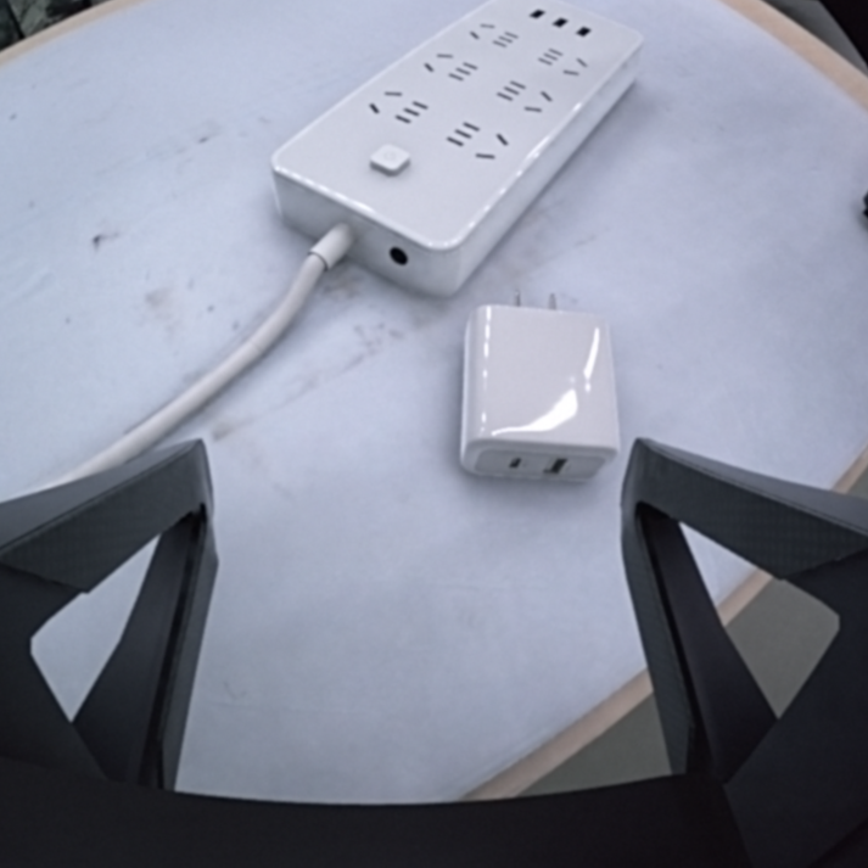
[request] Which is further off, the white wall charger plug located at (541,354) or the white power strip located at (397,157)?
[reply] white power strip
[request] Width of the white wall charger plug located at (541,354) please. Use centimeters.
[reply] 4.7
